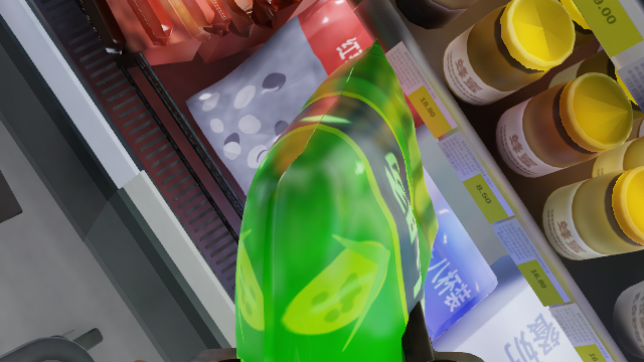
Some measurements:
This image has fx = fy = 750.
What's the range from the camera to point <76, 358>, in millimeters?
approx. 555 millimeters
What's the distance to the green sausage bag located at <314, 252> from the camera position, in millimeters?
approx. 138 millimeters
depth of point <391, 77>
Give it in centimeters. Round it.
approx. 26 centimeters
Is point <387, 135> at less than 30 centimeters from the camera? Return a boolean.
true
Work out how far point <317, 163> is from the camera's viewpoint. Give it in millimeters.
approx. 145 millimeters
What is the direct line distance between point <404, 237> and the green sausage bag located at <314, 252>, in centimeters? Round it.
approx. 5 centimeters
